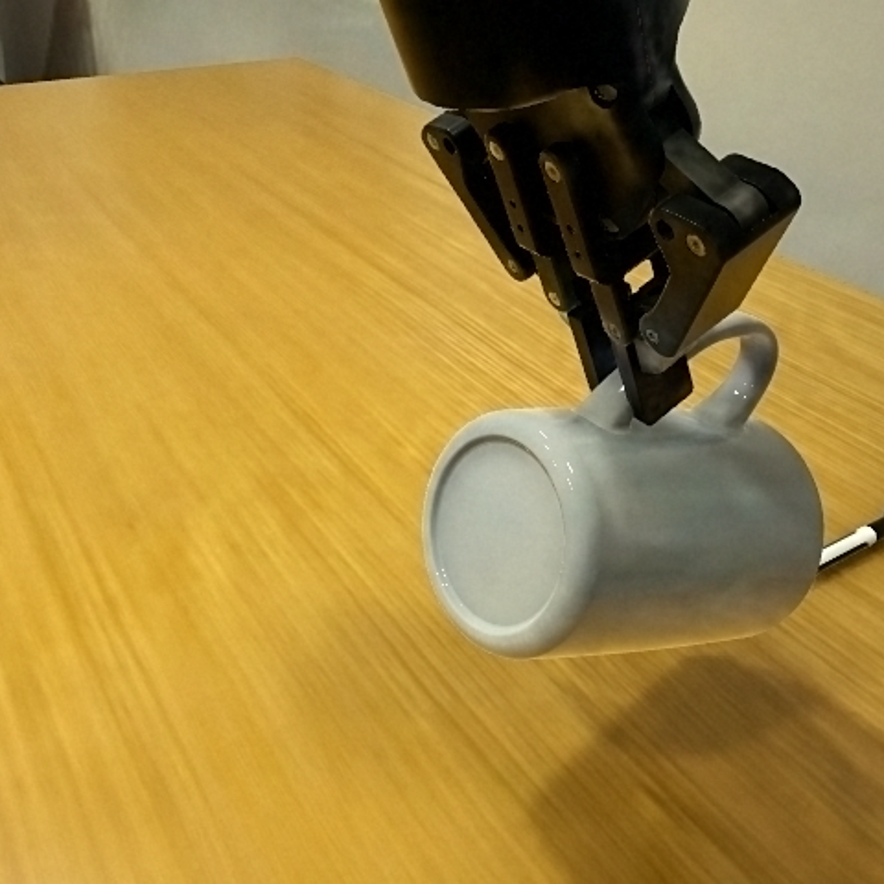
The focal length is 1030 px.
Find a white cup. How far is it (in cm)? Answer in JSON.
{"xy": [643, 529], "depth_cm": 31.5}
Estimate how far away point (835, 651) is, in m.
0.46
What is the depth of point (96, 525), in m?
0.54
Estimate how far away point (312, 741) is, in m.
0.41
